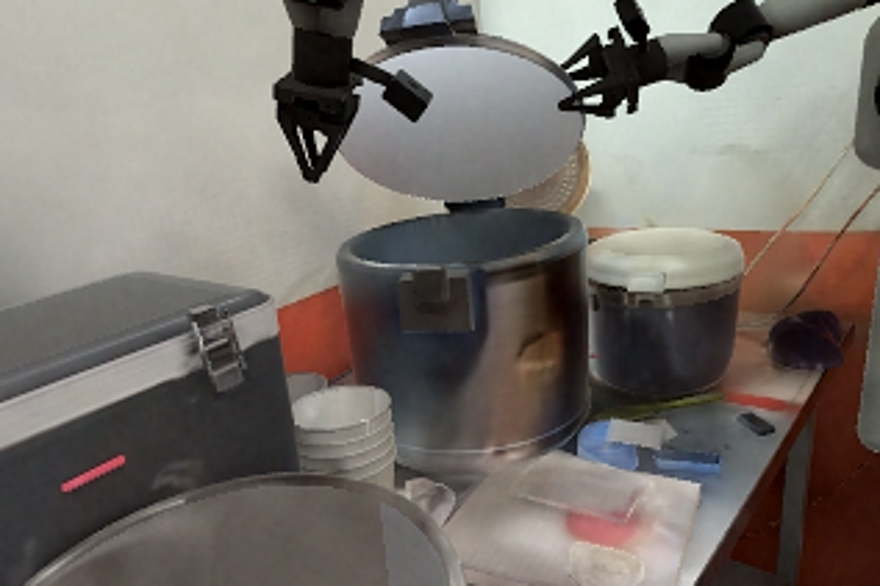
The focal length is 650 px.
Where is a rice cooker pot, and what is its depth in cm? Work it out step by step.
Location: (648, 326)
Edge pixels: (667, 228), (667, 396)
Size in the image = 396 − 228 = 168 px
Actual size ≈ 28.2 cm
Depth = focal length × actual size ÷ size in the image = 650 × 28.2 ÷ 168 = 109.1 cm
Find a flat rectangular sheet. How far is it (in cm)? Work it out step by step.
Location: (589, 481)
Edge pixels: (528, 470), (638, 501)
Size in the image = √((638 − 528)² + (501 − 470)²) = 114 px
Actual size ≈ 15.0 cm
Depth = focal length × actual size ÷ size in the image = 650 × 15.0 ÷ 114 = 85.5 cm
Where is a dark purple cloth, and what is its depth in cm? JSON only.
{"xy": [803, 351], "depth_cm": 111.3}
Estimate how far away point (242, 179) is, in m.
1.13
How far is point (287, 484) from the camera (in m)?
0.60
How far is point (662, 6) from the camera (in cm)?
128.3
